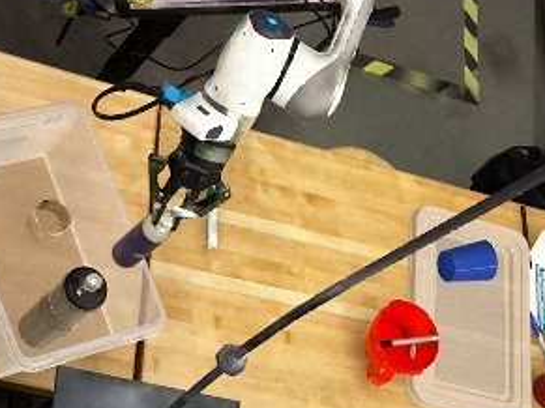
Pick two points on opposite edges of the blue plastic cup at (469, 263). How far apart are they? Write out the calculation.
True size ≈ 11.4 cm
Opposite edges: (438, 271), (495, 257)
Size in the image = √((495 − 438)² + (271 − 257)²) = 59 px
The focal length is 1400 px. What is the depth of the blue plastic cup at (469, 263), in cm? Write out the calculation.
Distance = focal length × true size / size in the image = 1400 × 11.4 / 59 = 270.5 cm
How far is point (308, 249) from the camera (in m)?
2.63
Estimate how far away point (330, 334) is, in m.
2.59
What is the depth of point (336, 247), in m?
2.66
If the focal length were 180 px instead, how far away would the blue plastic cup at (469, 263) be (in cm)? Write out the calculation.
Distance = focal length × true size / size in the image = 180 × 11.4 / 59 = 34.8 cm
